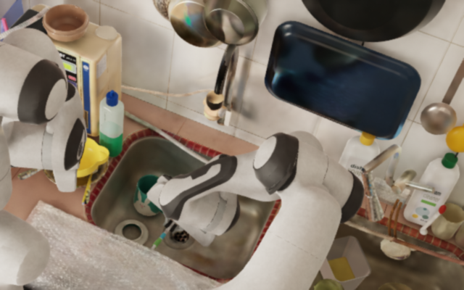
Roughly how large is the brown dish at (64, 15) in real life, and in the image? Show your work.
Real span ≈ 10.4 cm
Opposite edges: (42, 22), (89, 22)
Span in the image = 89 - 42 = 47 px
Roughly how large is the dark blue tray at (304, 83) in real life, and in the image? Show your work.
Real span ≈ 34.1 cm
Opposite edges: (269, 54), (411, 108)
Span in the image = sqrt((411 - 269)^2 + (108 - 54)^2) = 152 px
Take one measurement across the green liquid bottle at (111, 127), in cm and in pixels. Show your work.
Real span ≈ 5.8 cm
Opposite edges: (99, 127), (123, 127)
Span in the image = 123 - 99 = 24 px
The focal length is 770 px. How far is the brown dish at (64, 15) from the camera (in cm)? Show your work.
Depth = focal length * real span / span in the image = 770 * 10.4 / 47 = 170.4 cm
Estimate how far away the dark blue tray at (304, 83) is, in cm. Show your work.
Depth = focal length * real span / span in the image = 770 * 34.1 / 152 = 172.7 cm
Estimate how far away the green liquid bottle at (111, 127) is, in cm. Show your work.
Depth = focal length * real span / span in the image = 770 * 5.8 / 24 = 186.1 cm
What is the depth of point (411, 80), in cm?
166.7
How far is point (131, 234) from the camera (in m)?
2.015
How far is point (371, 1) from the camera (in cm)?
149.6
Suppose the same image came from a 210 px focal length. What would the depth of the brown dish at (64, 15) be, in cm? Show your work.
Depth = focal length * real span / span in the image = 210 * 10.4 / 47 = 46.5 cm
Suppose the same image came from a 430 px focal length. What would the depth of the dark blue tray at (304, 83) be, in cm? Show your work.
Depth = focal length * real span / span in the image = 430 * 34.1 / 152 = 96.5 cm
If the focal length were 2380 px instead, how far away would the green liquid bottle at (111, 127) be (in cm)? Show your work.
Depth = focal length * real span / span in the image = 2380 * 5.8 / 24 = 575.2 cm
